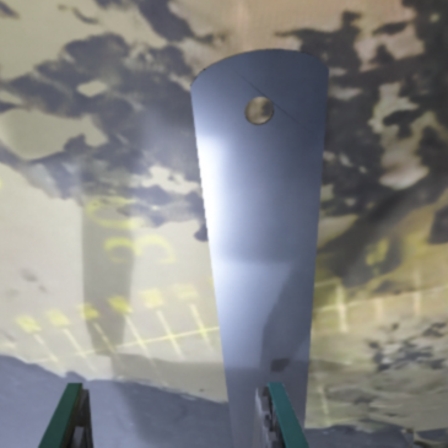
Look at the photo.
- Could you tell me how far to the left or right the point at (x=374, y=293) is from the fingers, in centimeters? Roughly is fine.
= right: 5
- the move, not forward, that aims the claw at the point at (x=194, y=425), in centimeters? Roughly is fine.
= right: 1, down: 3
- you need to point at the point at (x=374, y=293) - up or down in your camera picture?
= up
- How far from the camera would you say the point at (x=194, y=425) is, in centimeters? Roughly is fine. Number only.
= 15
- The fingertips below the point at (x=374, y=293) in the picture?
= yes
